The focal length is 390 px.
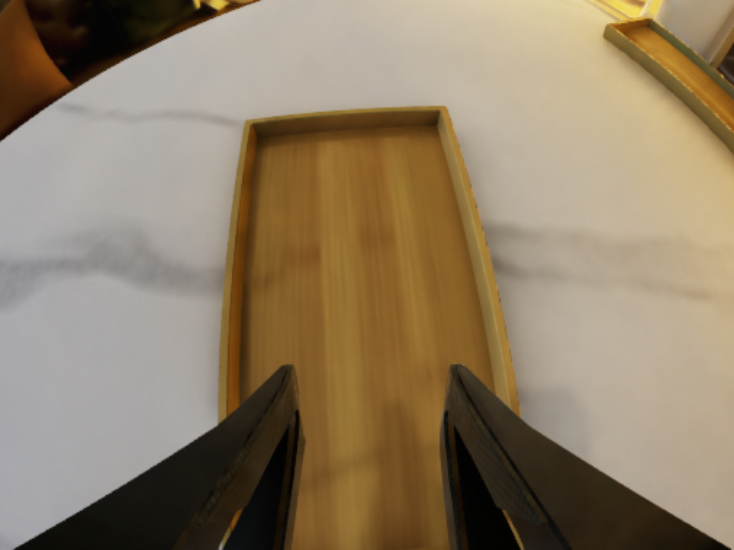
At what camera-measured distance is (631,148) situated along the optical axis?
265 mm

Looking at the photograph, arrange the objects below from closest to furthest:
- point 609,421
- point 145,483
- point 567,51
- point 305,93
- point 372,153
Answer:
point 145,483 < point 609,421 < point 372,153 < point 305,93 < point 567,51

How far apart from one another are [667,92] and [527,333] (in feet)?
1.166

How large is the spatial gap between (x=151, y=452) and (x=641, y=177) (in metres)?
0.385

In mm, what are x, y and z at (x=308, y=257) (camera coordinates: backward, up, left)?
(-216, 10, 33)

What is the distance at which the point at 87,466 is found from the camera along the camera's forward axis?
165mm

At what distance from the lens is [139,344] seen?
0.198 metres

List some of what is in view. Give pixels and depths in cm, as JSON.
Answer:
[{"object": "clear glass container", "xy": [634, 2], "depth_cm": 36.3}, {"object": "light wooden tray", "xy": [666, 57], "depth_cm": 33.5}]

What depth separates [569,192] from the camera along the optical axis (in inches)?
9.56

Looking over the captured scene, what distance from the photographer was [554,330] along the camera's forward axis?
20.2cm

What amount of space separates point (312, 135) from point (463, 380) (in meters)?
0.216

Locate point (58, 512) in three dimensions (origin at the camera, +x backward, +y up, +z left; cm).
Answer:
(-15.0, -14.6, 18.3)

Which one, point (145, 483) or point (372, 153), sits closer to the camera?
point (145, 483)

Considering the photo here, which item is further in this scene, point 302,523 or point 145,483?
point 302,523

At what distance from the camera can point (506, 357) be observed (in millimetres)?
176

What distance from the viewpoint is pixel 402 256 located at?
216 millimetres

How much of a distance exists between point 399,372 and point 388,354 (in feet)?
0.035

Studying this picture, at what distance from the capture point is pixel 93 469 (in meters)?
0.165
